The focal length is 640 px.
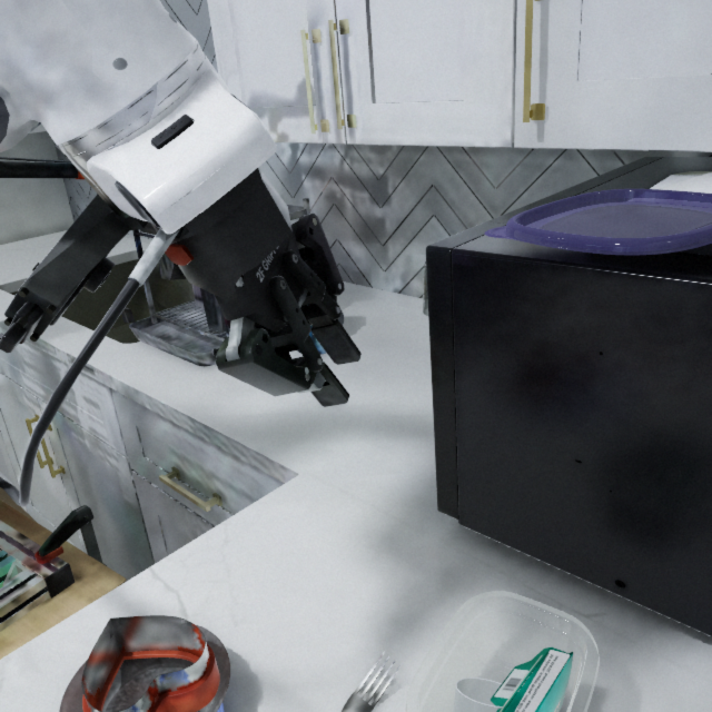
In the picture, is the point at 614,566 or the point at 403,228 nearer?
the point at 614,566

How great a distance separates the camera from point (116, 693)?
1.781ft

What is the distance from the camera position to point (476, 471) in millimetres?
648

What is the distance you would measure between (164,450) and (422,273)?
662 millimetres

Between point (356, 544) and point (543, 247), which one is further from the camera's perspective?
point (356, 544)

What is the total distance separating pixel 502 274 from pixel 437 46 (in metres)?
0.455

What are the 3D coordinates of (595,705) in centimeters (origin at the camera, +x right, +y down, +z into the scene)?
(19.3, 28.1, 51.7)

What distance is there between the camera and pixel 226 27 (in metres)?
1.097

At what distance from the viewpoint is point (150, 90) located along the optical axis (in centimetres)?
29.1

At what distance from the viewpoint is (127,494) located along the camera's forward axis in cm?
139.0

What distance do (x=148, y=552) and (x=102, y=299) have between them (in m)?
0.946

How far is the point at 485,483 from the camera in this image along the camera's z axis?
646mm

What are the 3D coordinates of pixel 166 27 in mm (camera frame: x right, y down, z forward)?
(-88, -153, 299)

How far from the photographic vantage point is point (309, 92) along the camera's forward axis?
3.210 ft

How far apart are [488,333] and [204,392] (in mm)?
645

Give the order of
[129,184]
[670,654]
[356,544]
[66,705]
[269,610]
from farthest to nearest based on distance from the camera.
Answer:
[356,544], [269,610], [670,654], [66,705], [129,184]

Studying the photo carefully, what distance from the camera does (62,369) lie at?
1.402 meters

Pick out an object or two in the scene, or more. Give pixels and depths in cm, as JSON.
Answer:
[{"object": "steel fork", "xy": [358, 703], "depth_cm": 53.2}, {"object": "purple lid", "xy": [610, 213], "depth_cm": 55.6}]
